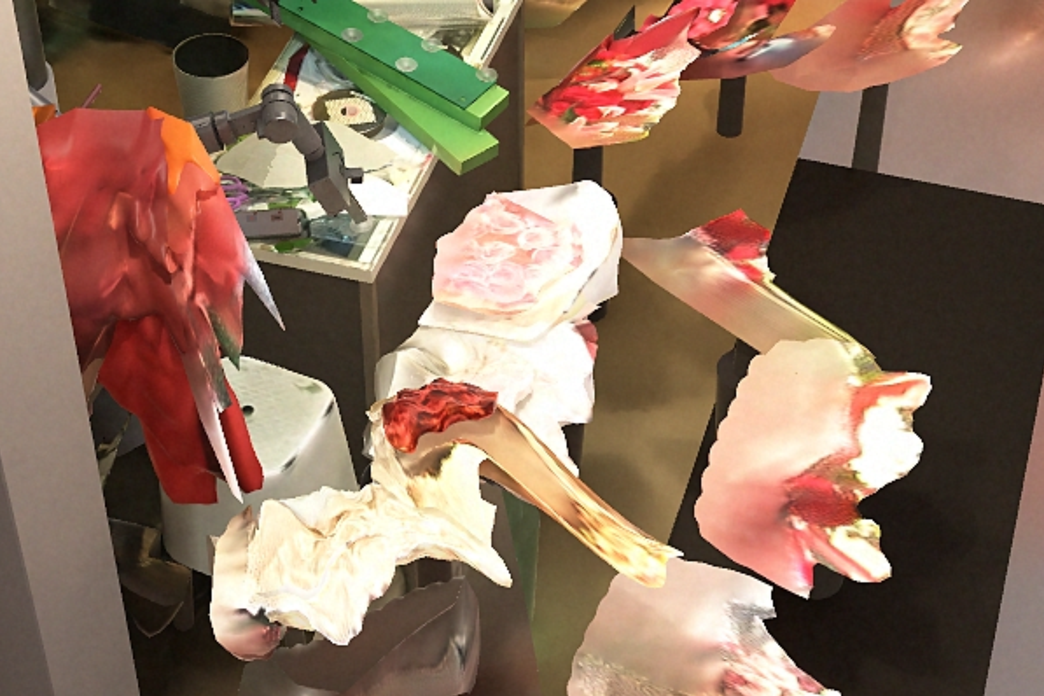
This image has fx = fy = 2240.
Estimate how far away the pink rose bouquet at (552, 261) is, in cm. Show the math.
Actual size ≈ 36.0 cm
Opposite edges: (437, 242), (616, 272)
Size in the image = √((616 - 437)² + (272 - 242)²) = 181 px
Distance from the camera = focal length × actual size / size in the image = 2240 × 36.0 / 181 = 445.5 cm
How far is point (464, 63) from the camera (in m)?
4.428
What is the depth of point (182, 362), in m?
3.653
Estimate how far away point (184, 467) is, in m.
3.875
